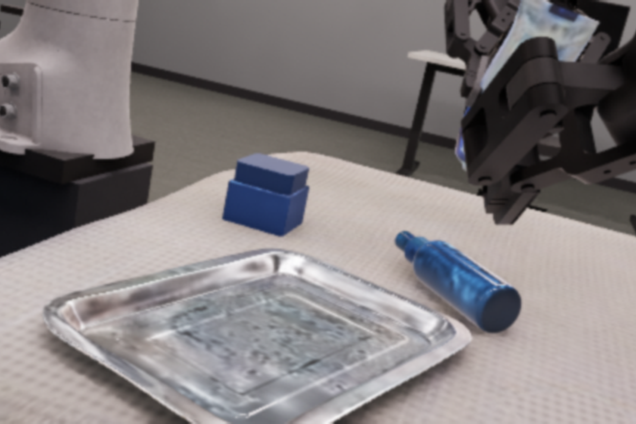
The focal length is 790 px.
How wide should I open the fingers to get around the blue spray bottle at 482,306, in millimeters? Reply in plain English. It's about 40 mm across.
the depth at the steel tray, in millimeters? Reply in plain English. 464 mm from the camera.
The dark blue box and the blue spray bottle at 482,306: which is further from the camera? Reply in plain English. The dark blue box, it's more distant.
